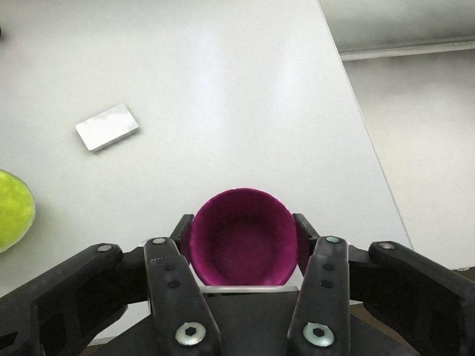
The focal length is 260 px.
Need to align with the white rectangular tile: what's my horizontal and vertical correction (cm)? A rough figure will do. left by 12 and up by 6
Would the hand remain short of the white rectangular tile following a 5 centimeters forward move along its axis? Yep.
